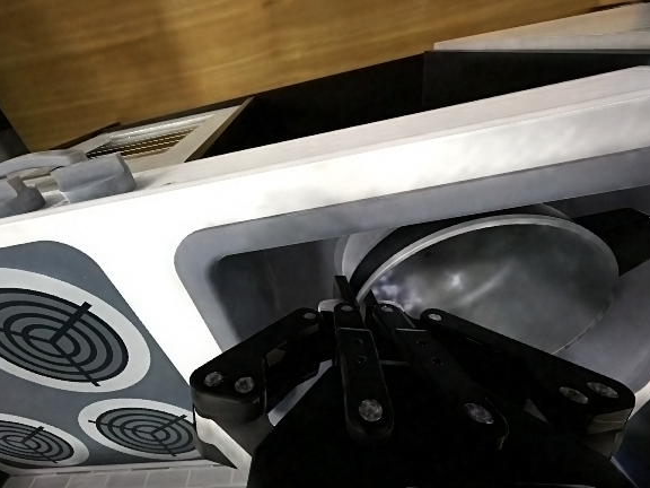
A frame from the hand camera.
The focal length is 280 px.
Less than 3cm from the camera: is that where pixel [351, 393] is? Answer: No
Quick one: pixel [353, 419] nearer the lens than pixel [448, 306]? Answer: Yes
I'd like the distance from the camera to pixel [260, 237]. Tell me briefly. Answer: Approximately 11.7cm.
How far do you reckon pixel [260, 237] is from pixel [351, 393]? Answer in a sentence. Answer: It's about 7.0cm.
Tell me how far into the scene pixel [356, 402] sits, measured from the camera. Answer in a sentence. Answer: I'd say 7.0cm.
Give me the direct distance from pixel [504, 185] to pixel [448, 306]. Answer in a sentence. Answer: The distance is about 13.7cm.
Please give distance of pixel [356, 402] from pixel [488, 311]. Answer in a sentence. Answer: That's roughly 17.8cm.
